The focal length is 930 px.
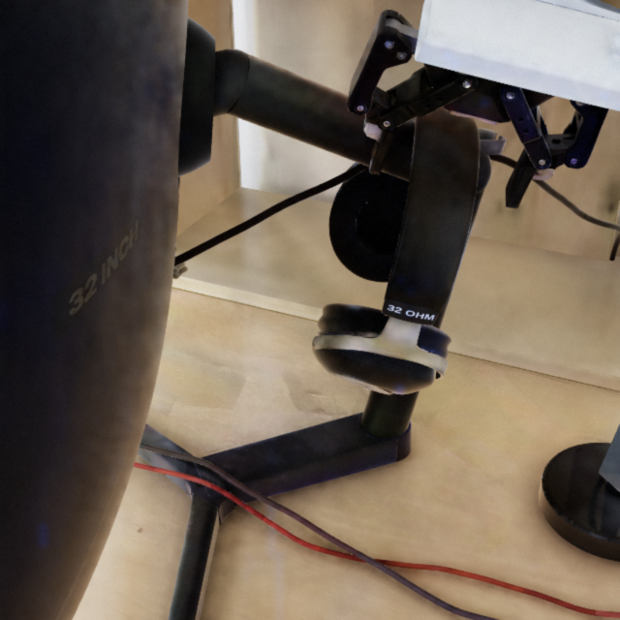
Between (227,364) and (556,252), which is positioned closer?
(227,364)

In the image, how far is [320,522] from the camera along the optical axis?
74.7 centimetres

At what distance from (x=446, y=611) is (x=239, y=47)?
0.795 m

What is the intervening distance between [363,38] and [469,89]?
62.6 cm

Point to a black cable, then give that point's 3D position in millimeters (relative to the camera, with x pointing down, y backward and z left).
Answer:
[290,201], at (-80, -687, 15)

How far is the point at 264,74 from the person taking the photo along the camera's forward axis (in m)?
0.595

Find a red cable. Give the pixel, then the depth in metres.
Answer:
(412, 565), 0.701 metres

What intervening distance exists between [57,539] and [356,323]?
30.0cm

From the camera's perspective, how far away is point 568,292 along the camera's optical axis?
1023 millimetres

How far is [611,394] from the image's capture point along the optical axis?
889 millimetres

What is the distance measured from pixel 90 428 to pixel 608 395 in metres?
0.601

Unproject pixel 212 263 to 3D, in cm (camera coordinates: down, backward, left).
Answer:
(-5.3, -108.3, 11.3)

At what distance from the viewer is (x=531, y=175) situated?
58.6 centimetres

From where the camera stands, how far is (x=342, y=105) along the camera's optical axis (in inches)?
24.67

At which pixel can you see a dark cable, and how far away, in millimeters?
(295, 516), 721 millimeters

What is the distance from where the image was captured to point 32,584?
1.361 feet

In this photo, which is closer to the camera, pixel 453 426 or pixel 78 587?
pixel 78 587

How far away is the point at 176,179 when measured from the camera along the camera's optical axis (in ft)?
1.850

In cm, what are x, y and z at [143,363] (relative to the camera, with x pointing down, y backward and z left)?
(2.9, -50.1, 8.9)

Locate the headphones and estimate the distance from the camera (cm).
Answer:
(375, 237), 78.3 cm

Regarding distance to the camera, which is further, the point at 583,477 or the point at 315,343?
the point at 583,477
